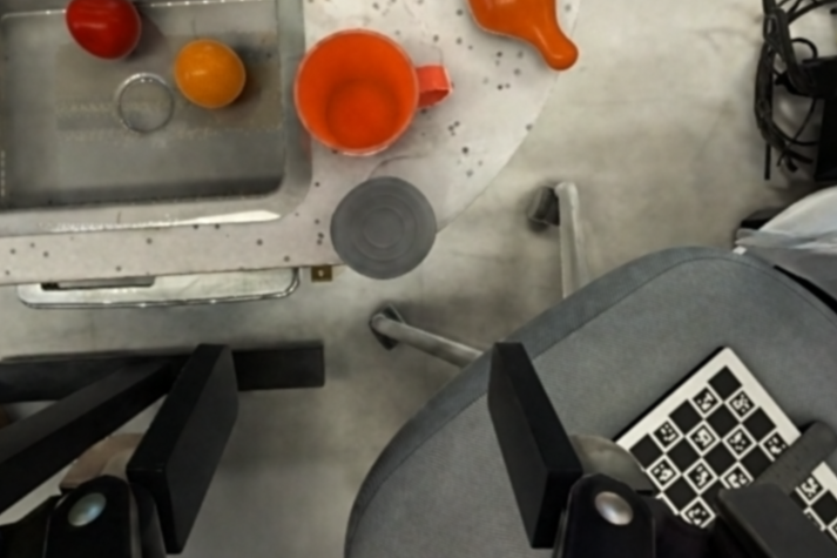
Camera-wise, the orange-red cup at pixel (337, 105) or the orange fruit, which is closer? the orange-red cup
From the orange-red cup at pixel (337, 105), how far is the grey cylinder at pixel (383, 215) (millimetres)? 90 mm
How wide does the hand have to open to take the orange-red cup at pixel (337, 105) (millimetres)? 58 mm
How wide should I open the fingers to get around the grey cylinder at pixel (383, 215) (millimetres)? 43 mm
